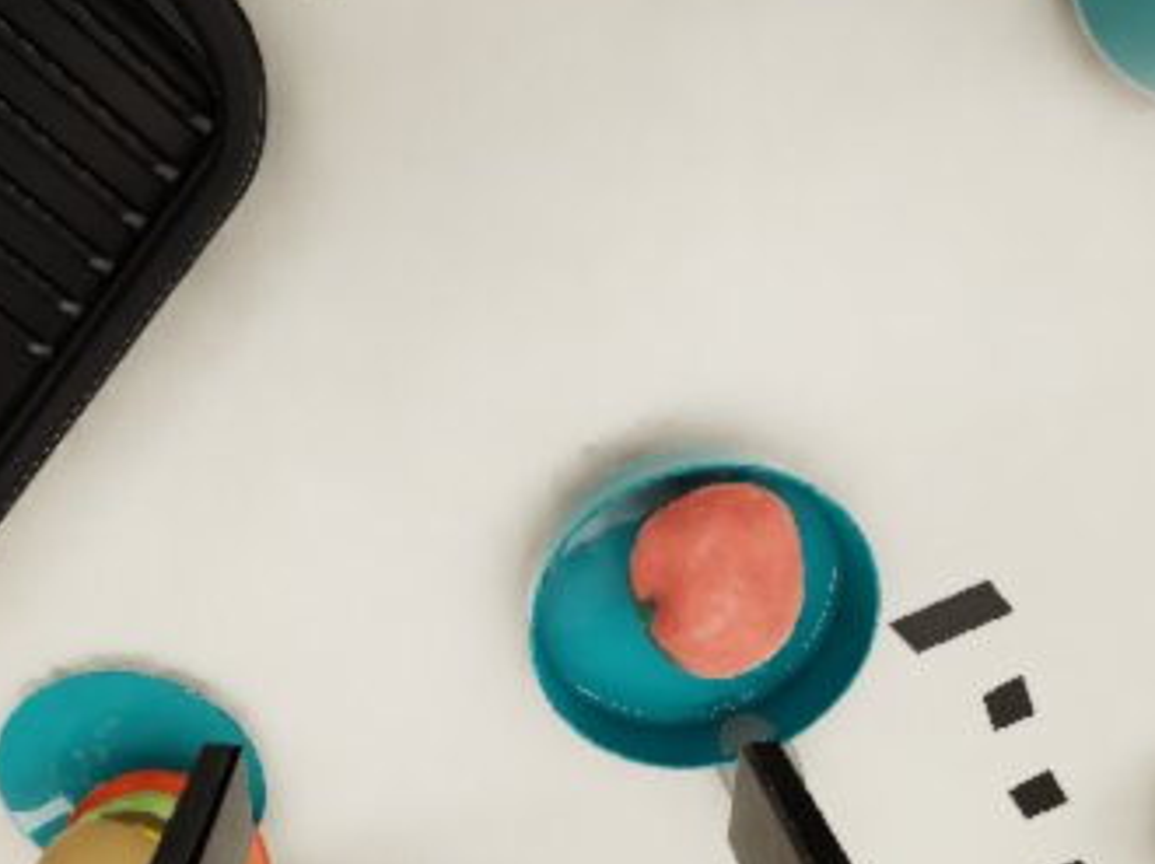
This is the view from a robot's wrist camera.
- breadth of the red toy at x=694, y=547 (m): 0.052
